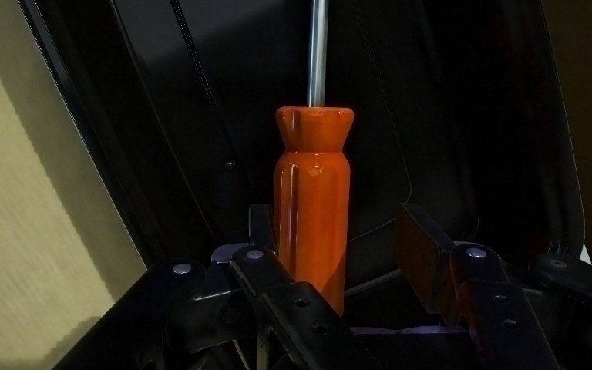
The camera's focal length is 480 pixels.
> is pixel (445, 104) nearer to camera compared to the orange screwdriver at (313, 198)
No.
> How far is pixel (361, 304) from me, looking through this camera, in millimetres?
Somewhere near 210 millimetres.
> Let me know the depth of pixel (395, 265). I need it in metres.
0.217 metres or so.
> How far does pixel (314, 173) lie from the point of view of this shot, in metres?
It's 0.173 metres away.
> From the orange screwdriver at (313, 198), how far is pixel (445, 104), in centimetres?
About 7.5 centimetres.
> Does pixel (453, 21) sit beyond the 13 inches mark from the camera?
No.
